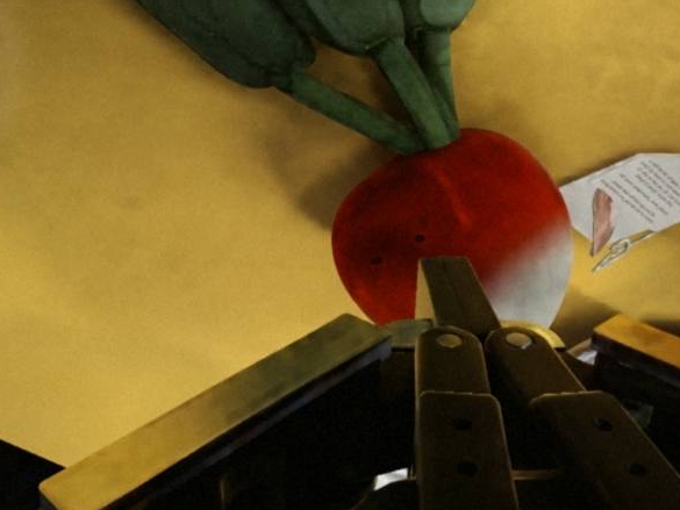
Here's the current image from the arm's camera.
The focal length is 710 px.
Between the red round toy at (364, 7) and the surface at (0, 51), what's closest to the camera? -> The red round toy at (364, 7).
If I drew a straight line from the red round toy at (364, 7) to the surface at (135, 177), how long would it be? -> Approx. 128 mm.
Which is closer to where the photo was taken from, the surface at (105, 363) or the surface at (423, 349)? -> The surface at (423, 349).
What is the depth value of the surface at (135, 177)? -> Approx. 280 mm.
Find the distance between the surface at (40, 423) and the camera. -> Approx. 423 mm.
